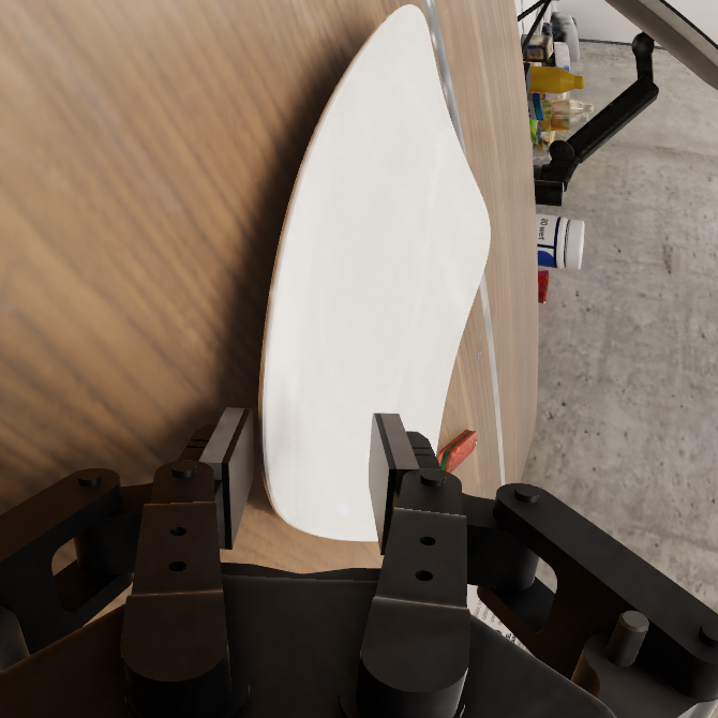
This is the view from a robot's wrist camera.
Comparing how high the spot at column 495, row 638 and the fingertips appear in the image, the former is lower.
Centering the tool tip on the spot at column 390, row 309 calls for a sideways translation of 3 cm to the right.
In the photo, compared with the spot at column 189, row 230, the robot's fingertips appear lower.
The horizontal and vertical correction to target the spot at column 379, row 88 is 2 cm to the right and 11 cm up.
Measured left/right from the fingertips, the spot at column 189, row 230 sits 3 cm to the left.
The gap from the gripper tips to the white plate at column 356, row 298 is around 10 cm.
